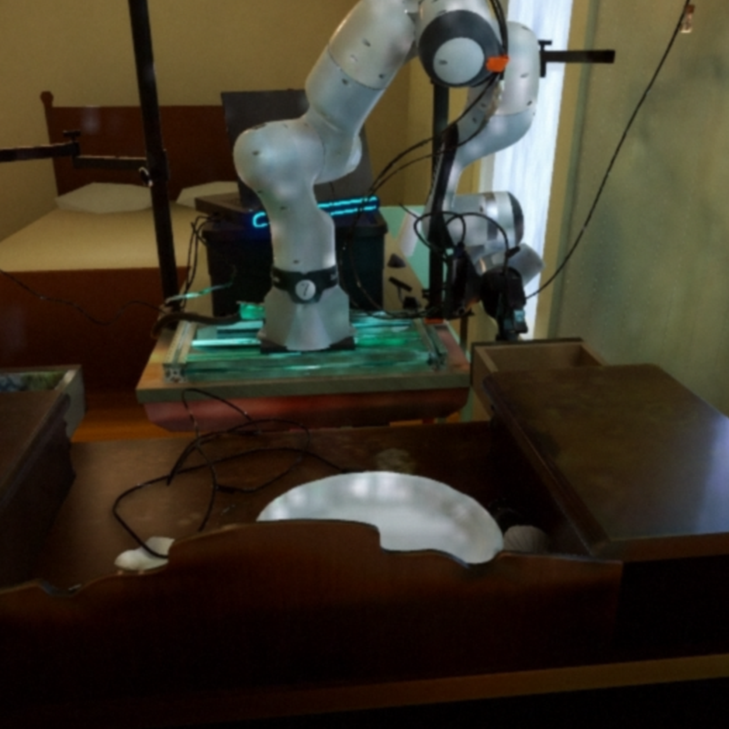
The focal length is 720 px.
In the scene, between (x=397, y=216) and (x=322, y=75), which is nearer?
(x=322, y=75)

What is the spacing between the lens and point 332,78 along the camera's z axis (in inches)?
41.56

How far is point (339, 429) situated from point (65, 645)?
0.531 metres

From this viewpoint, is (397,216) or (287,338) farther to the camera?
(397,216)

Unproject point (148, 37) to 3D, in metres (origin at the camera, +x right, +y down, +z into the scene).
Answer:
(-0.401, -0.608, 1.323)

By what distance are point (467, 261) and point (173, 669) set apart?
86.7cm

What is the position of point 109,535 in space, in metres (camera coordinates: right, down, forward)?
(-0.287, 0.192, 0.809)

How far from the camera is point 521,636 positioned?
24.29 inches

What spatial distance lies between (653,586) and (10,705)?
0.544 meters

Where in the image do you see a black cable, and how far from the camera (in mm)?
(213, 472), 792 mm

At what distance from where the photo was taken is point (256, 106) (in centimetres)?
149.4

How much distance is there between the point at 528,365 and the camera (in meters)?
1.126

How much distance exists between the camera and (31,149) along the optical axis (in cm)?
144.0

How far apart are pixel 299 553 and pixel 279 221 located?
0.762 metres

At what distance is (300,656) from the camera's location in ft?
1.964

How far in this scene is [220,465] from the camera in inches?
37.48

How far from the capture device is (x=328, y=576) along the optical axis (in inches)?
22.46

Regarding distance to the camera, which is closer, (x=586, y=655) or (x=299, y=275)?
(x=586, y=655)
